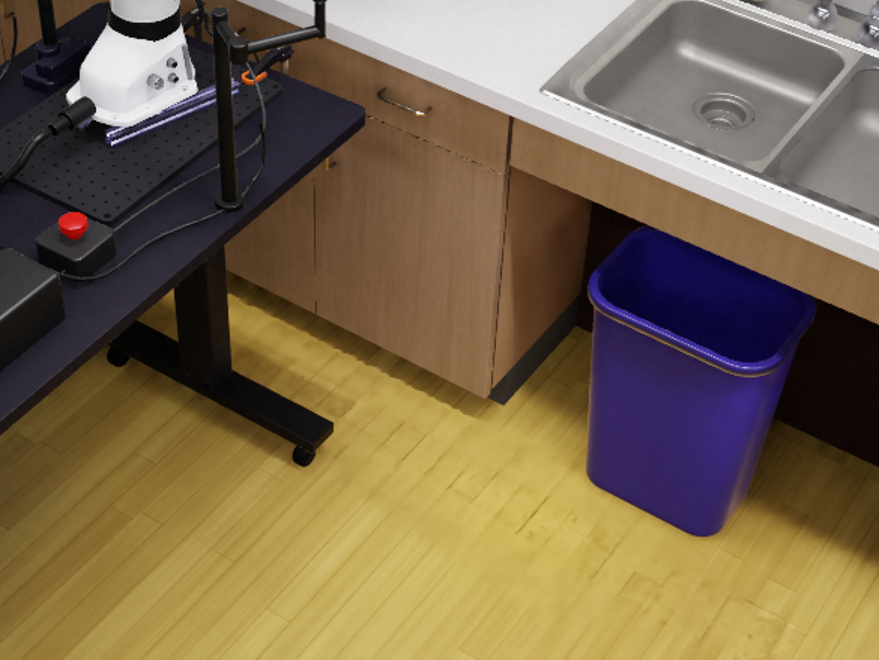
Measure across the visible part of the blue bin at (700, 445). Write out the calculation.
True size ≈ 36.6 cm
Edges: (592, 350), (772, 419)
Size in the image = √((772 - 592)² + (419 - 350)²) = 193 px
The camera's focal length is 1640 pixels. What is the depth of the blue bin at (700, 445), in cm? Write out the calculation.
Depth = focal length × true size / size in the image = 1640 × 36.6 / 193 = 311.0 cm
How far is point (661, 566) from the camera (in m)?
3.166
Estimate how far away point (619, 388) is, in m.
3.080
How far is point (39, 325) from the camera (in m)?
2.324
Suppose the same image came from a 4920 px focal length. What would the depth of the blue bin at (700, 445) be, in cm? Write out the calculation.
Depth = focal length × true size / size in the image = 4920 × 36.6 / 193 = 933.0 cm
